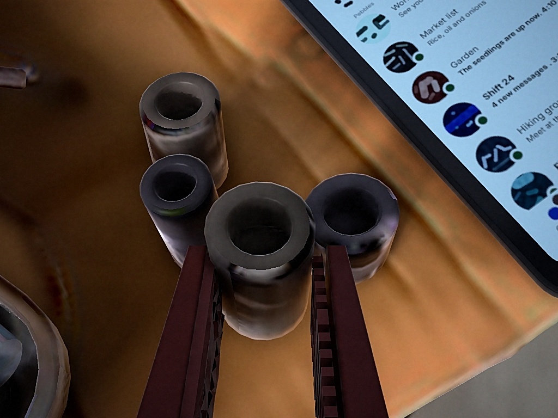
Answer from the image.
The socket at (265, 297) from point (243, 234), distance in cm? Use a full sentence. The real-world distance between the socket at (265, 297) and point (243, 234) is approximately 1.6 centimeters.
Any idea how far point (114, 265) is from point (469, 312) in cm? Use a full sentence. The estimated distance from point (469, 312) to point (114, 265) is 10.1 centimeters.
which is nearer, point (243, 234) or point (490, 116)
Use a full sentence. From the camera's viewpoint, the closer of point (243, 234) and point (490, 116) is point (243, 234).
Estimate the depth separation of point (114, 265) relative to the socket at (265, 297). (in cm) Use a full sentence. From the viewpoint, point (114, 265) is farther than the socket at (265, 297) by approximately 5.5 centimeters.
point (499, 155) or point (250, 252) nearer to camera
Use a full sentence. Checking point (499, 155) against point (250, 252), the one with less depth is point (250, 252).
